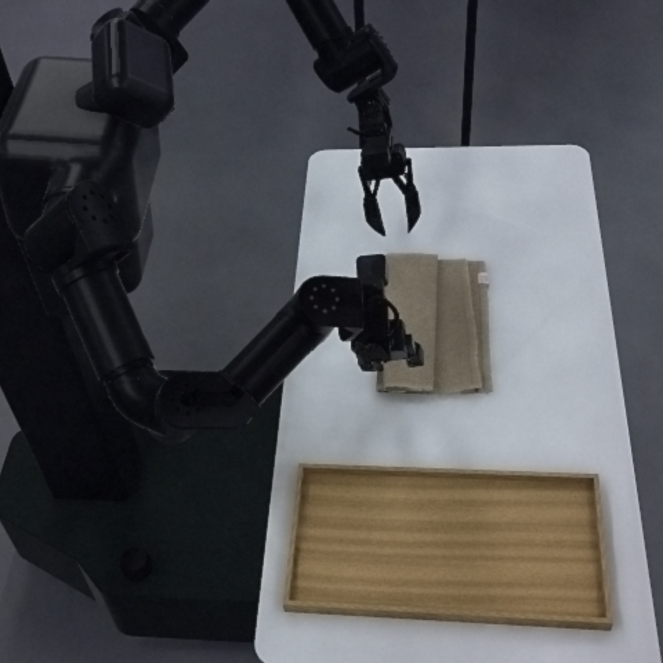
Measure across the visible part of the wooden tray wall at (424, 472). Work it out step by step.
True size ≈ 47.5 cm
Edges: (302, 468), (593, 478)
Size in pixels = √((593 − 302)² + (478 − 468)²) = 291 px
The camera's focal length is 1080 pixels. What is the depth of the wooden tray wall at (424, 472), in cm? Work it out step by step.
Distance = focal length × true size / size in pixels = 1080 × 47.5 / 291 = 176.3 cm
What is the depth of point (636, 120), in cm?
355.3
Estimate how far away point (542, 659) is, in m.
1.585
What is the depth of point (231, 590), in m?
2.235
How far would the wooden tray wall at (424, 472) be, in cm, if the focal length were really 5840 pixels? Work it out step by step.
Distance = focal length × true size / size in pixels = 5840 × 47.5 / 291 = 953.3 cm
